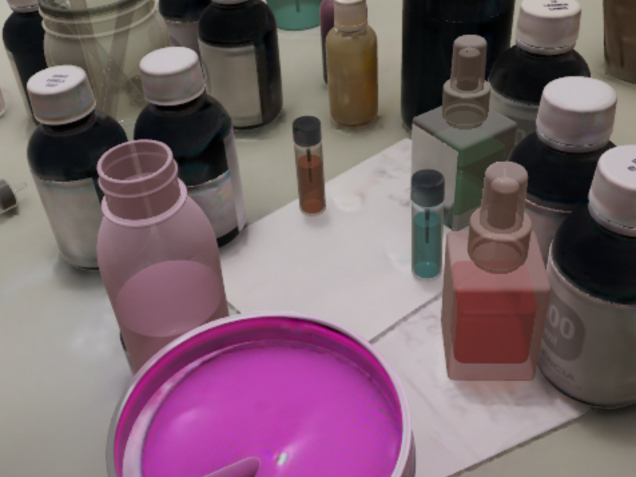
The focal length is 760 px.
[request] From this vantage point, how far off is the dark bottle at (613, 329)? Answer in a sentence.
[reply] The camera is separated from the dark bottle at (613, 329) by 27.5 cm.
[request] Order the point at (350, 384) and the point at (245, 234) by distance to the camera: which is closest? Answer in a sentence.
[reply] Of the point at (350, 384) and the point at (245, 234), nearest the camera position is the point at (350, 384).
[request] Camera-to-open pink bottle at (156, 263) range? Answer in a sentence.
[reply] The camera is separated from the open pink bottle at (156, 263) by 26.9 cm.
